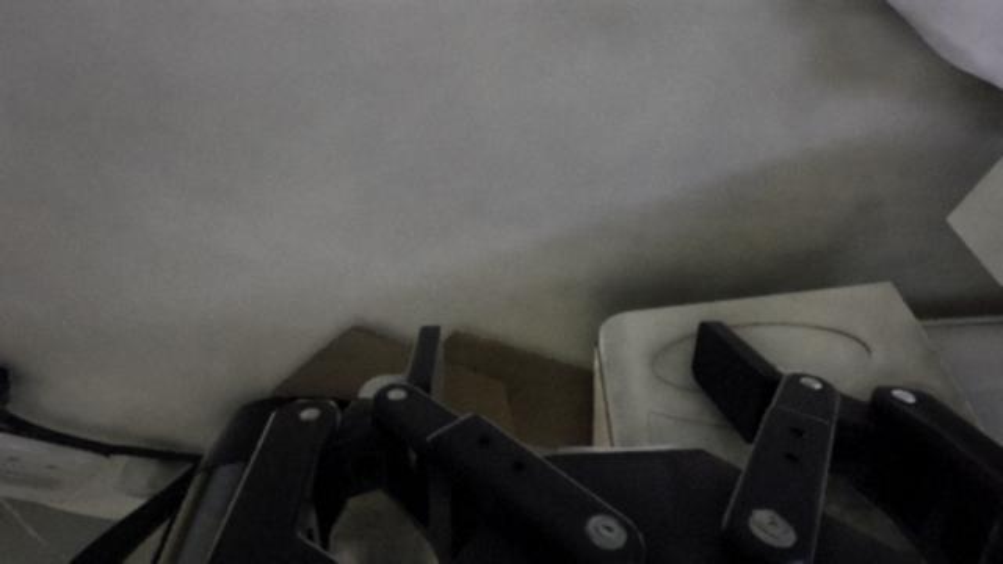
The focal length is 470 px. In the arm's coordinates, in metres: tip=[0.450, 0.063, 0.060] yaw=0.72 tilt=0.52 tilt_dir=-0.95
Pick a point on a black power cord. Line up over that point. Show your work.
Black power cord: pixel (7, 387)
Spot straight below the gripper: (556, 260)
Offset right in the image ≈ -0.295 m
Offset up in the image ≈ -0.110 m
Image right, in the arm's axes = (cos(yaw), sin(yaw)) = (cos(0.72), sin(0.72)) = (0.752, 0.659)
Image up, in the arm's axes = (-sin(yaw), cos(yaw)) = (-0.659, 0.752)
Move = offset right * image right + offset up * image up = -0.295 * (0.752, 0.659) + (-0.110) * (-0.659, 0.752) = (-0.149, -0.277) m
Goal = tip + move = (0.450, 0.063) + (-0.149, -0.277) = (0.301, -0.214) m
Length of the move = sqrt((-0.149)^2 + (-0.277)^2) = 0.315 m
Already lined up (within 0.02 m)? 0.315 >= 0.02, so no
